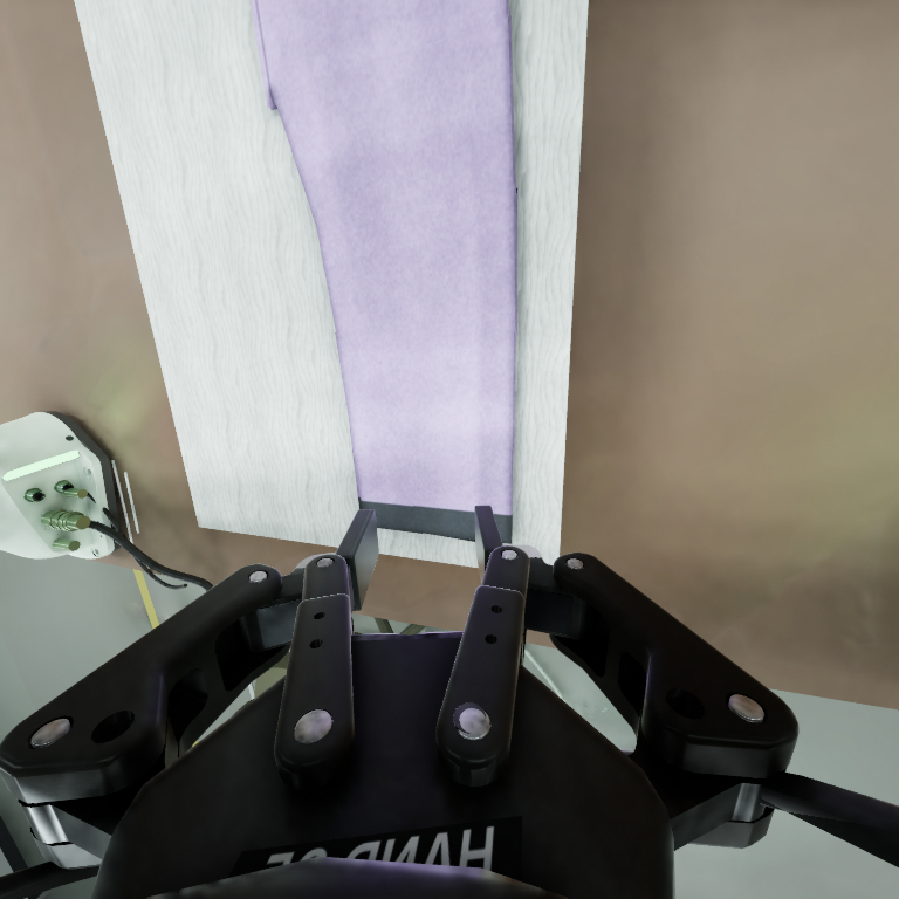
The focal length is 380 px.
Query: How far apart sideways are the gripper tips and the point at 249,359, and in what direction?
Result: Best guess: 15.5 cm to the left.
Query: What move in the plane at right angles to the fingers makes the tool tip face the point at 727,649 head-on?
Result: Approximately 27.2 cm to the right and 20.1 cm down.
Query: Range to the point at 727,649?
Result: The point at 727,649 sits about 35.5 cm away.
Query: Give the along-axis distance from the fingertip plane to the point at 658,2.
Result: Approx. 17.5 cm.
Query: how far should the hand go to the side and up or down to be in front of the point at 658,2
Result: I'd say 15.0 cm to the right and 29.1 cm up.
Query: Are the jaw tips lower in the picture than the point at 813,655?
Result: No.
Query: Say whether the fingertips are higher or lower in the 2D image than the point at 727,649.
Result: In the 2D image, the fingertips appear higher than the point at 727,649.
